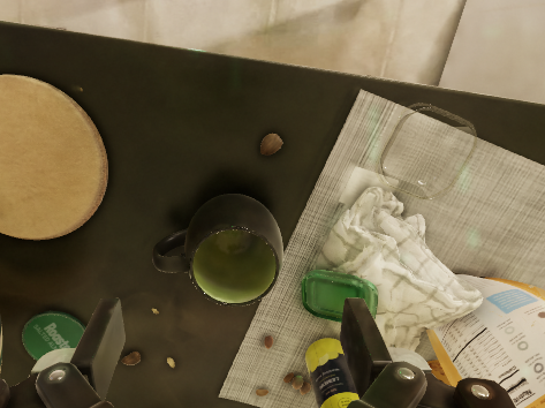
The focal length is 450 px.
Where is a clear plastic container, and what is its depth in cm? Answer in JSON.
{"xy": [415, 167], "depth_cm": 50.3}
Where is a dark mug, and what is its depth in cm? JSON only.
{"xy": [219, 242], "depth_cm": 52.9}
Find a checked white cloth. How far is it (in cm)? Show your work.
Location: (410, 289)
Edge pixels: (342, 213), (444, 324)
Span in pixels = sqrt((444 - 342)^2 + (324 - 213)^2) = 151 px
Physical span ≈ 17.6 cm
Distance from the camera = focal length * physical span / span in pixels = 450 * 17.6 / 151 = 52.5 cm
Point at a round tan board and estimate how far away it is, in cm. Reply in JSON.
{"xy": [0, 129], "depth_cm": 47.4}
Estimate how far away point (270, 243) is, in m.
0.422
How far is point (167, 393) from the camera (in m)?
0.636
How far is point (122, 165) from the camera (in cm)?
50.1
